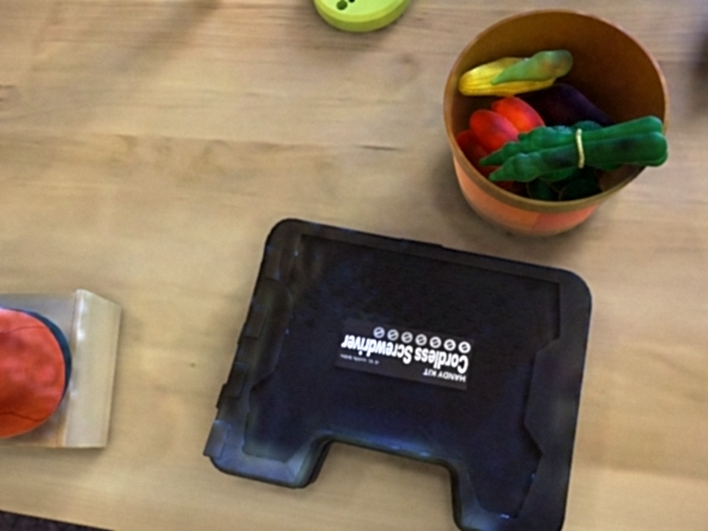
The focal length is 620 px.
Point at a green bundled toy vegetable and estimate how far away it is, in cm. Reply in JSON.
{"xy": [578, 150], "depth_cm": 36.4}
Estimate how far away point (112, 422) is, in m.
0.48
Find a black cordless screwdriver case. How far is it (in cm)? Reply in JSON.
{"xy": [406, 333], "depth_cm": 40.5}
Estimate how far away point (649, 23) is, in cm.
50.3
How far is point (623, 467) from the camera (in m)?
0.42
